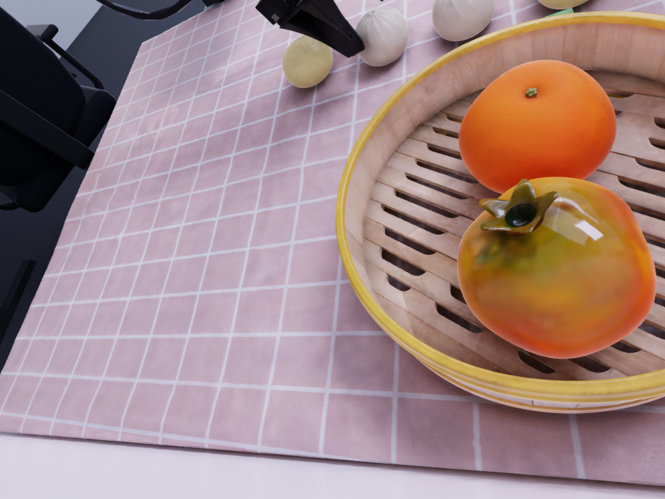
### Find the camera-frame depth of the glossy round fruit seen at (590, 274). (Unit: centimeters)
The distance between the lens and the glossy round fruit seen at (590, 274) is 13.8 centimeters.

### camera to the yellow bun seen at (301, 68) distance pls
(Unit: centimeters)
The yellow bun seen at (301, 68) appears at a camera distance of 38.6 centimeters.

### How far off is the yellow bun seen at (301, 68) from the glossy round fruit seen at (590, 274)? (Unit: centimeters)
Taking depth into account, the glossy round fruit seen at (590, 274) and the yellow bun seen at (301, 68) are 33.4 centimeters apart.

